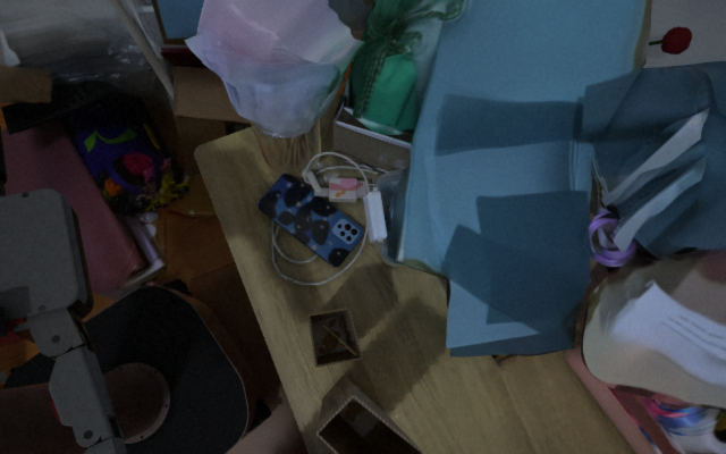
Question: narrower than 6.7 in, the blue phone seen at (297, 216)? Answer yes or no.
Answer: yes

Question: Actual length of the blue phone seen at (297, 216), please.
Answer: approximately 6.7 in

